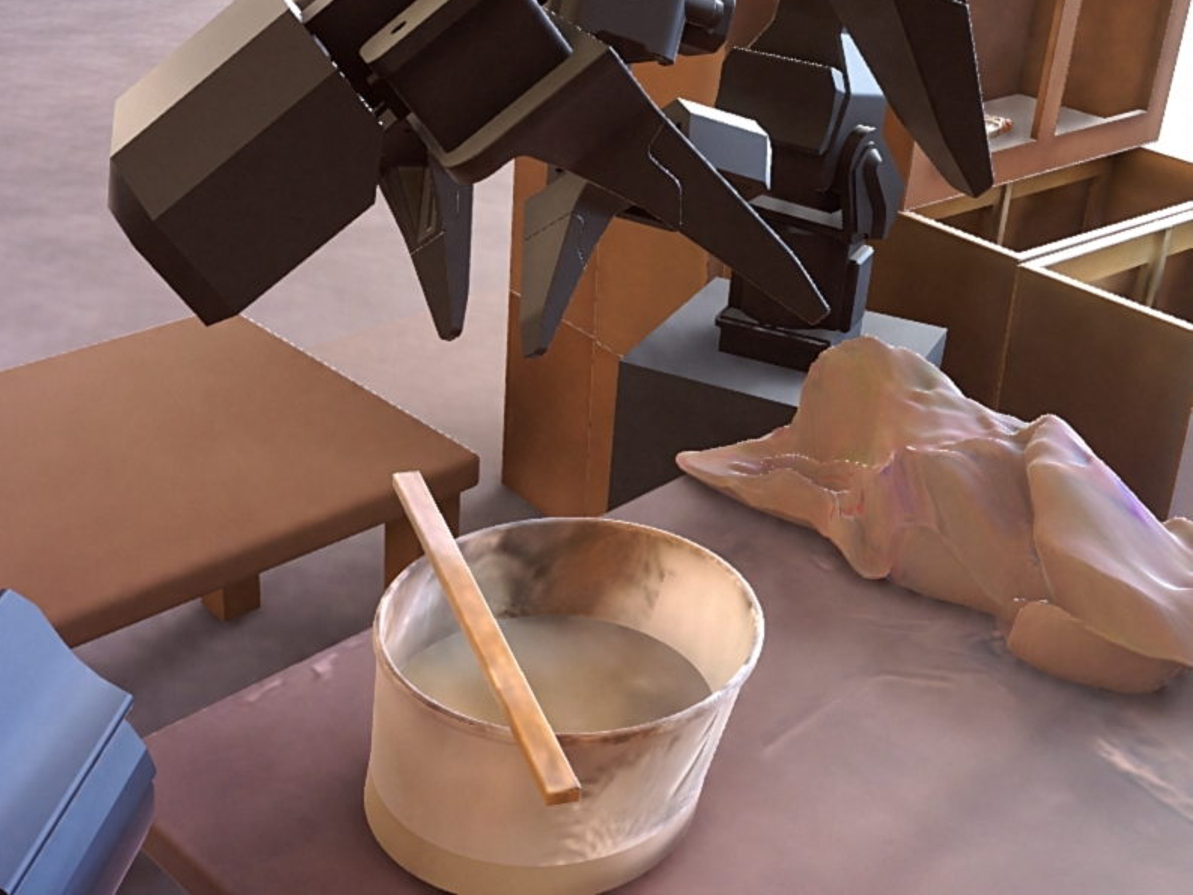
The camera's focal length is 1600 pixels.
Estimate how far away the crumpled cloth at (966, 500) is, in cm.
66.4
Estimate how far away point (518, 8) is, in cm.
23.1
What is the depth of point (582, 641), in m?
0.576
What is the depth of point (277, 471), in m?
1.002
